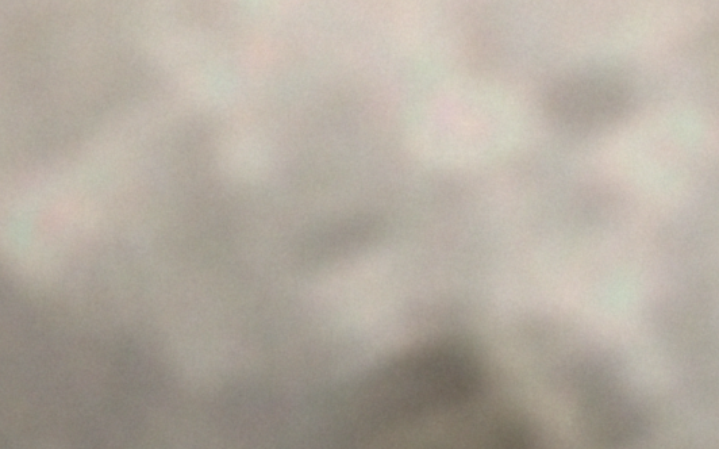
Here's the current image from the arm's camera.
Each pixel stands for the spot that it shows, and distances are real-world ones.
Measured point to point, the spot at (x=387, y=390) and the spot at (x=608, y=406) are 3.1 cm apart.
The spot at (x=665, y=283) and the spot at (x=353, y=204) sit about 4.4 cm from each other.
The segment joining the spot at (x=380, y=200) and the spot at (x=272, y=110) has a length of 1.9 cm.
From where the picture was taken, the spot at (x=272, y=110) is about 22.3 cm away.
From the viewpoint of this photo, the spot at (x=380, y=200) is 22.3 cm away.
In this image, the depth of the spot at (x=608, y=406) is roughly 22.5 cm.
